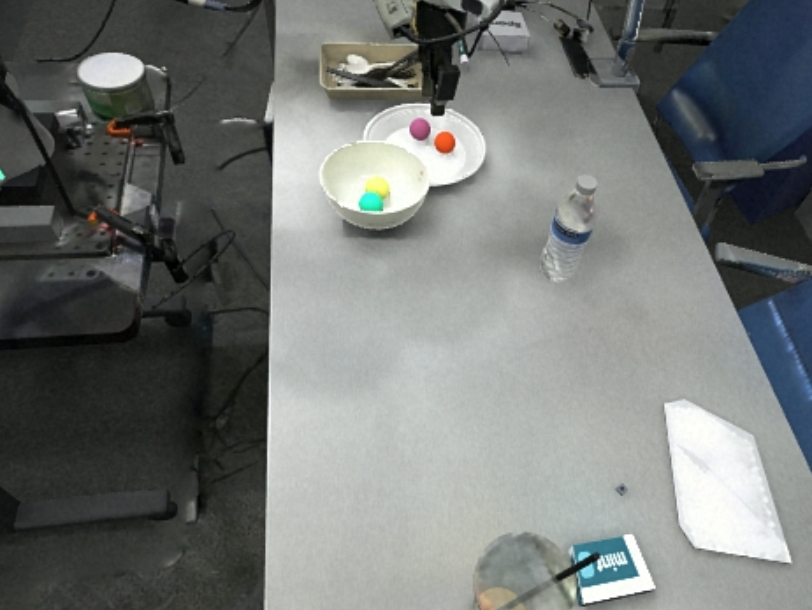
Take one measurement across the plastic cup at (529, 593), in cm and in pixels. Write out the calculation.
Actual span ≈ 9.9 cm
Edges: (472, 576), (572, 607)
Span in pixels = √((572 − 472)² + (607 − 576)²) = 105 px
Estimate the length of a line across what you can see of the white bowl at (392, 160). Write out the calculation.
Actual span ≈ 17.5 cm
Edges: (321, 184), (430, 184)
Span in pixels = 430 − 321 = 109 px
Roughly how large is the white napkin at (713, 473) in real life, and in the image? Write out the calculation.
Actual span ≈ 22.1 cm
Edges: (693, 404), (738, 555)
Span in pixels = √((738 − 693)² + (555 − 404)²) = 158 px
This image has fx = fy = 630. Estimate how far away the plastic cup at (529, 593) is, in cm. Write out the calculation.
Distance = focal length × actual span / span in pixels = 630 × 9.9 / 105 = 59.4 cm
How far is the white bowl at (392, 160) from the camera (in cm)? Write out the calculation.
Distance = focal length × actual span / span in pixels = 630 × 17.5 / 109 = 101.1 cm
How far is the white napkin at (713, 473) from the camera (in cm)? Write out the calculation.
Distance = focal length × actual span / span in pixels = 630 × 22.1 / 158 = 88.1 cm
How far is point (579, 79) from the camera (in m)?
1.367
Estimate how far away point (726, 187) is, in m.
1.537
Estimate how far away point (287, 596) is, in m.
0.722
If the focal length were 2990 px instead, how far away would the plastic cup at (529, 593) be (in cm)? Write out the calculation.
Distance = focal length × actual span / span in pixels = 2990 × 9.9 / 105 = 281.9 cm
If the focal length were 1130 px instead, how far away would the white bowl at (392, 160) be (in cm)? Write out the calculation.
Distance = focal length × actual span / span in pixels = 1130 × 17.5 / 109 = 181.4 cm
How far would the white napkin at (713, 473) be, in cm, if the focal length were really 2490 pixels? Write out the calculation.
Distance = focal length × actual span / span in pixels = 2490 × 22.1 / 158 = 348.3 cm
